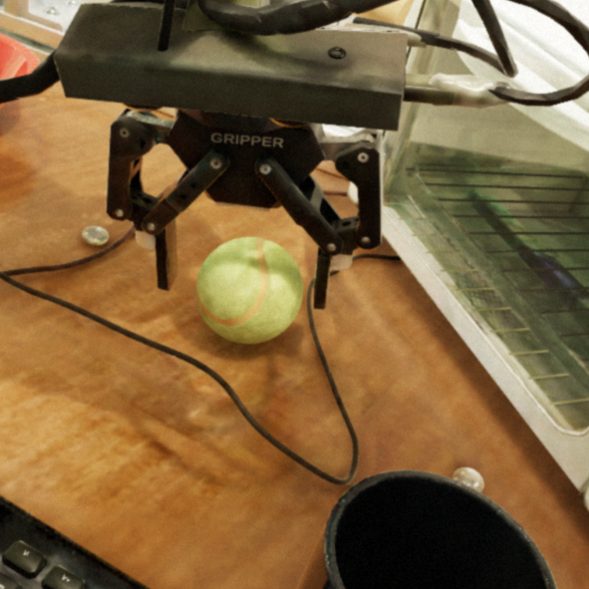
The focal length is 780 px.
Straight-line distance, the spot at (x=138, y=345) to the yellow tennis ball at (x=265, y=297), in inches?
Answer:
3.2 inches
How far does the camera sit from the spot at (x=375, y=16), in inches?
Answer:
23.9 inches
I need to know: is the cord at (x=327, y=477) over 40 inches from the camera?
Answer:
no
does the spot at (x=79, y=443) sit closer to the lens than the spot at (x=48, y=155) does
Answer:
yes
What's the z-distance of the yellow tennis ball at (x=265, y=297) from the camera, in inches?
Answer:
17.3 inches
i need the depth for the spot at (x=302, y=528)
Measure in inches.
Answer:
15.0 inches
